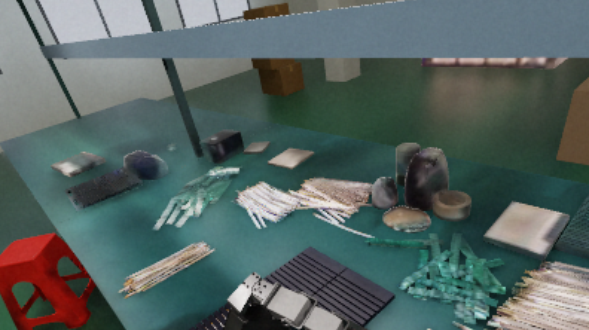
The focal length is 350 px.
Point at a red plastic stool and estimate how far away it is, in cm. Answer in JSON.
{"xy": [36, 263], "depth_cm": 176.7}
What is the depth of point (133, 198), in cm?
145.5
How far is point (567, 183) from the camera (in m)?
1.039
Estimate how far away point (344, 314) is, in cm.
75.4
